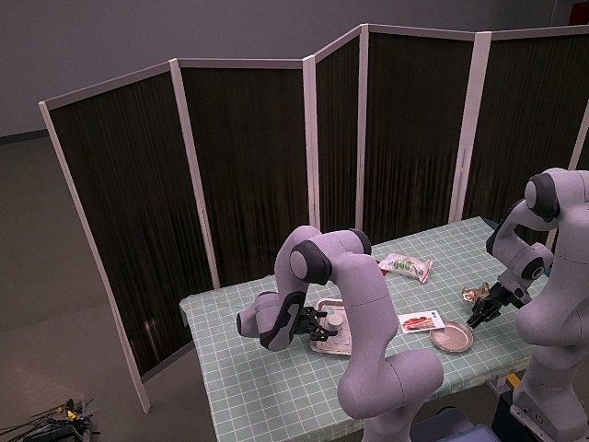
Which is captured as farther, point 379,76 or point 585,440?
point 379,76

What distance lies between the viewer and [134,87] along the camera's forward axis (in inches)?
67.71

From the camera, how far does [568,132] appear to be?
2134 millimetres

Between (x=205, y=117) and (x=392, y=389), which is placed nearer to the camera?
(x=392, y=389)

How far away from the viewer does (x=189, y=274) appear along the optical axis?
7.322ft

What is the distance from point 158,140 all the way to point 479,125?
4.300 ft

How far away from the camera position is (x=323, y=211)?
7.125 feet

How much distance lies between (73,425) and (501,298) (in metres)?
1.896

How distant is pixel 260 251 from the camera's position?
2.247 m

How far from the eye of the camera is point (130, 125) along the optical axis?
5.772 feet

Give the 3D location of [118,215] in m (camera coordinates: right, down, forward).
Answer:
(-0.660, -0.019, 1.856)

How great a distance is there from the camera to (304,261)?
114.3 cm

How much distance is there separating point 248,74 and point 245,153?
323 mm

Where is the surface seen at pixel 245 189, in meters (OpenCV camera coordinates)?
(-0.206, -0.133, 2.076)

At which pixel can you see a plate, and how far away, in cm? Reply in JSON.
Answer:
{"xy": [461, 339], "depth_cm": 165.8}

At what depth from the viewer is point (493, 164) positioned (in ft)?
7.180

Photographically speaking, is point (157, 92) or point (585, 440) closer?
point (585, 440)

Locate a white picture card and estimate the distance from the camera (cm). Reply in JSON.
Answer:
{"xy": [409, 319], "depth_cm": 173.8}

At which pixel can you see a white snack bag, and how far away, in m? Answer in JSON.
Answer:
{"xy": [386, 264], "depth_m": 1.964}

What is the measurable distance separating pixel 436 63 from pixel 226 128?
2.937 feet
